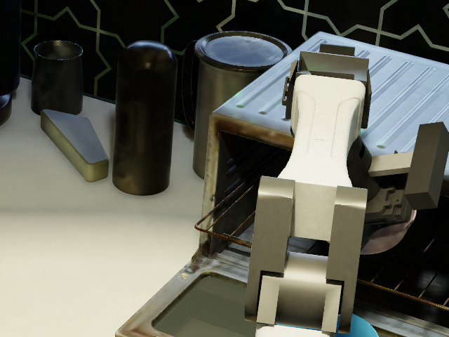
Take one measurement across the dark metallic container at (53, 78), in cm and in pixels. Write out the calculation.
Actual size ~ 7.3 cm
Edge pixels: (31, 78), (82, 78)
Size in the image = 82 - 31 = 51 px
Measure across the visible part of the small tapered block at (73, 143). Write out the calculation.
Actual size ~ 5.9 cm
Edge pixels: (62, 153), (93, 127)
Size in the image = sqrt((93 - 62)**2 + (153 - 127)**2) = 40 px
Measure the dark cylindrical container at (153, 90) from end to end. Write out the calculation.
Actual size ~ 21.0 cm
Edge pixels: (141, 195), (148, 40)
Size in the image = sqrt((148 - 141)**2 + (195 - 40)**2) = 155 px
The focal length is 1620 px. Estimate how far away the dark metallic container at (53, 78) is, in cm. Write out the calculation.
Depth = focal length * actual size / size in the image = 1620 * 7.3 / 51 = 231.9 cm
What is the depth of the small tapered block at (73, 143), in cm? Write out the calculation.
Depth = focal length * actual size / size in the image = 1620 * 5.9 / 40 = 238.9 cm
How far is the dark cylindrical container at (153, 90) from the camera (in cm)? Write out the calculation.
Depth = focal length * actual size / size in the image = 1620 * 21.0 / 155 = 219.5 cm
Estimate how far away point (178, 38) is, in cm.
230.3
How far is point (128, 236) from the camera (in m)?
2.053
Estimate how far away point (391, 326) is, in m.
1.775
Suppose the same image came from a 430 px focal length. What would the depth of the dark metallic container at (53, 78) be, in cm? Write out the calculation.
Depth = focal length * actual size / size in the image = 430 * 7.3 / 51 = 61.5 cm
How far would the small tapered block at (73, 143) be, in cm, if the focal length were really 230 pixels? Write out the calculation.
Depth = focal length * actual size / size in the image = 230 * 5.9 / 40 = 33.9 cm
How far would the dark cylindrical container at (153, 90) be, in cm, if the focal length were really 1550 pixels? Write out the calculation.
Depth = focal length * actual size / size in the image = 1550 * 21.0 / 155 = 210.0 cm
